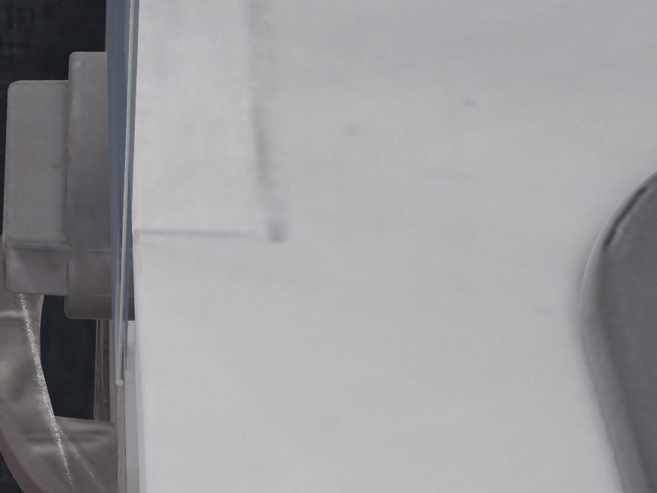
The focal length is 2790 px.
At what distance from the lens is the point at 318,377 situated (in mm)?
275

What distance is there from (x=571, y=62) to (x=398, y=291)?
58mm

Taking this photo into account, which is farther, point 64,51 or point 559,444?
point 64,51

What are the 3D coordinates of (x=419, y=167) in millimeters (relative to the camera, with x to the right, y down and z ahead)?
(10, -9, 312)

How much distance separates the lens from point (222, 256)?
0.962 feet

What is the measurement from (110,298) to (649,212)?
0.456ft

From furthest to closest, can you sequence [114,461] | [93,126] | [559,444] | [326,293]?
1. [114,461]
2. [93,126]
3. [326,293]
4. [559,444]

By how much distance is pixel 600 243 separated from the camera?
0.292 meters

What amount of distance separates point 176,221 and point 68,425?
226 mm

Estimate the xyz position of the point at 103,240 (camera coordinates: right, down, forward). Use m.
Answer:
(-0.033, -0.001, 0.408)

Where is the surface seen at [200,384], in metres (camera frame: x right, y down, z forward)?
(-0.013, 0.014, 0.273)

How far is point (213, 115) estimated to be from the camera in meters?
0.319

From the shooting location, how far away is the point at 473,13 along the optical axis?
0.346 m

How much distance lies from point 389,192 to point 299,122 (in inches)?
0.70

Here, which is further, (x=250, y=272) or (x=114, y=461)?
(x=114, y=461)

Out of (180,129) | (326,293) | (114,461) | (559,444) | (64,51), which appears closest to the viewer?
(559,444)

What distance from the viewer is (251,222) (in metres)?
0.300

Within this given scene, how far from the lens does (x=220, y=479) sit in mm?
260

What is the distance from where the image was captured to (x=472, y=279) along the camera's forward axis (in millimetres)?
293

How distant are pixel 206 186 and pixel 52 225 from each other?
110 mm

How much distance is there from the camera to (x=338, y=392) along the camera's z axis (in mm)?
273

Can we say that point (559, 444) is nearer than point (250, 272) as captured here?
Yes

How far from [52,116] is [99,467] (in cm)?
9.9
